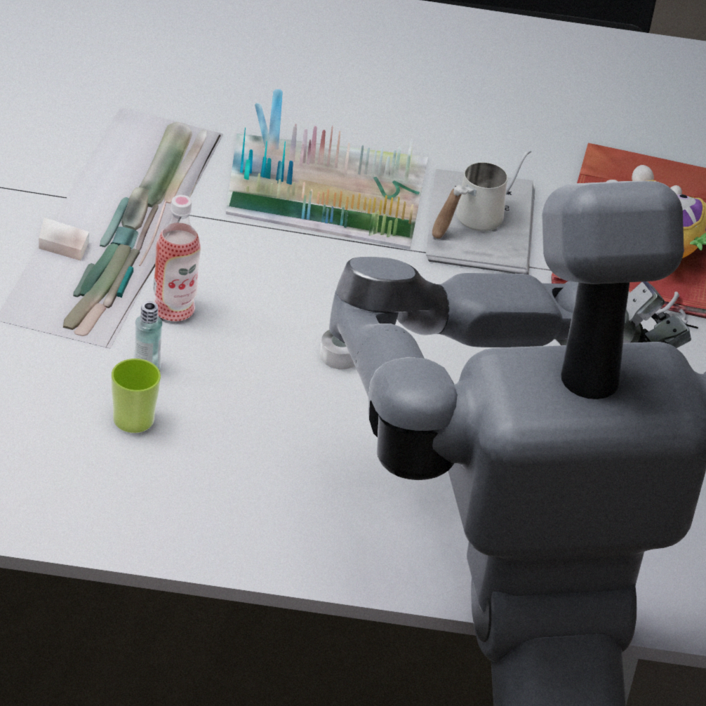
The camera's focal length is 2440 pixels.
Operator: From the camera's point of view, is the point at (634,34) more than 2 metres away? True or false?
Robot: True
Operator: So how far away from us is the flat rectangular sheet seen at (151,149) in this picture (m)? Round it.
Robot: 4.1
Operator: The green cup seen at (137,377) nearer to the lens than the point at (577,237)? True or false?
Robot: False
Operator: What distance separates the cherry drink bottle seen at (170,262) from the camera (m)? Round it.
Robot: 3.7
